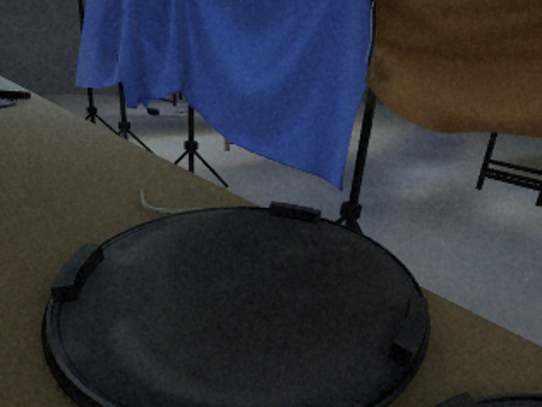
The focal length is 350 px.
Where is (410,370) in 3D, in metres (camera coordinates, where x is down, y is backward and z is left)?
(0.072, -0.145, -0.062)

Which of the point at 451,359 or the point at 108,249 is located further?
the point at 108,249

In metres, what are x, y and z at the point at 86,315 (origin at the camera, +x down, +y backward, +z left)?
(0.053, -0.174, 0.085)

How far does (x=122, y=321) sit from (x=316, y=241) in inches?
5.43

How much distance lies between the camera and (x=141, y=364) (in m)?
0.147

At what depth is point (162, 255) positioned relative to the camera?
0.228 meters

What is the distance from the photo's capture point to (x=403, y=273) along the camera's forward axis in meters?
0.218

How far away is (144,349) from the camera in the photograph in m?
0.155

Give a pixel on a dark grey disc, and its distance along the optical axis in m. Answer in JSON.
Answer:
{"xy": [347, 320], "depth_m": 0.176}

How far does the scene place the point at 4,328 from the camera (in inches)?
6.59

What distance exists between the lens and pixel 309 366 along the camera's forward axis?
0.148 meters

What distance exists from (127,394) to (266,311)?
0.070 metres

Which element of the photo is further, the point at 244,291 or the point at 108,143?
the point at 108,143

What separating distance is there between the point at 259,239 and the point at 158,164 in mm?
226

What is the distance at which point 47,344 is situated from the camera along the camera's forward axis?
15.6cm

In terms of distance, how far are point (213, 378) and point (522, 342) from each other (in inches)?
6.09

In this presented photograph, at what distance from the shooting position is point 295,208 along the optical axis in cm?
28.9

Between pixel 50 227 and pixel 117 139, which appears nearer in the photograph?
pixel 50 227
